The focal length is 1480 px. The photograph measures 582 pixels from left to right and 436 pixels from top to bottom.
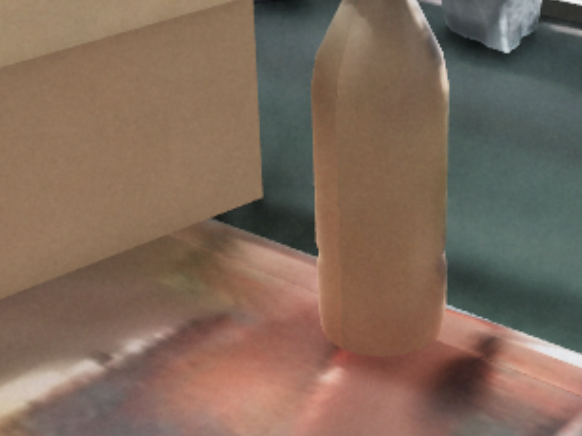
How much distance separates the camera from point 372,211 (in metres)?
0.702

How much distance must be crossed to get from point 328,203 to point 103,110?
0.557ft

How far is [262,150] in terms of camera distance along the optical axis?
103.5 cm

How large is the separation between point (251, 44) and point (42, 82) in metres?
0.142

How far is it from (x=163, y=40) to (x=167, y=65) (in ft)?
0.050

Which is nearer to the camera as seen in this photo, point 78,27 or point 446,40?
point 78,27

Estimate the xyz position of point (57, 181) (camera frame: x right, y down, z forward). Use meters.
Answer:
(-0.129, -0.020, 0.814)

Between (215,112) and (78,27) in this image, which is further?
(215,112)

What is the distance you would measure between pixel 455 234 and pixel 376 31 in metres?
0.262

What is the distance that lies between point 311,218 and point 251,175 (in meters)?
0.054

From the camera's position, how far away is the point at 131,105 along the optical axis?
0.830 m

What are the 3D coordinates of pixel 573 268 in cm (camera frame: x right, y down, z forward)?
(16.6, 2.9, 86.5)

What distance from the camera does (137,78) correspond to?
0.827 meters

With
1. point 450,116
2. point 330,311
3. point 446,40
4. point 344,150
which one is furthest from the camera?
point 446,40

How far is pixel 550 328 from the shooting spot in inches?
31.67

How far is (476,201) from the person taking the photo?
0.949m

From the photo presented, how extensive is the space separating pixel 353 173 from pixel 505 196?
11.07 inches

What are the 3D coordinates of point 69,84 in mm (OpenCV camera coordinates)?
(-120, -72, 798)

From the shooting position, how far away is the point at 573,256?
2.879 feet

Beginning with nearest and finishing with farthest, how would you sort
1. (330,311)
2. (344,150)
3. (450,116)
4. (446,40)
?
(344,150), (330,311), (450,116), (446,40)

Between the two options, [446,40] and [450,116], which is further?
[446,40]

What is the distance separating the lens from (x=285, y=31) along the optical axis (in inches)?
49.56

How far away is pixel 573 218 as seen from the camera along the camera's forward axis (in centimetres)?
92.2
